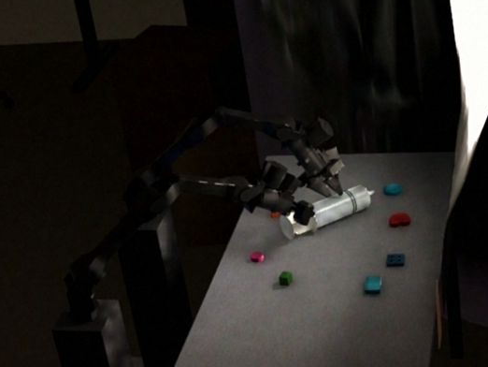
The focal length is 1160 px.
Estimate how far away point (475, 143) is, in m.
2.85
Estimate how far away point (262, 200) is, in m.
3.13
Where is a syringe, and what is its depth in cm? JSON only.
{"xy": [336, 204], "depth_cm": 329.8}
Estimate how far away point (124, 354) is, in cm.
317.6
